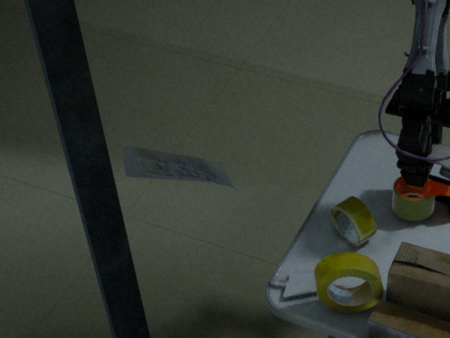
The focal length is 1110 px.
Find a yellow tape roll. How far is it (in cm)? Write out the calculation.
Location: (340, 302)
Edge pixels: (315, 282), (382, 282)
Size in the image = 382 - 315 = 67 px
Physical size ~ 13.2 cm
Distance from the camera = focal length * physical size / size in the image = 1110 * 13.2 / 67 = 218.7 cm
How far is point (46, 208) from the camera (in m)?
3.566
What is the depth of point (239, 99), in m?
3.876
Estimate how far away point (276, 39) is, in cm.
410.9
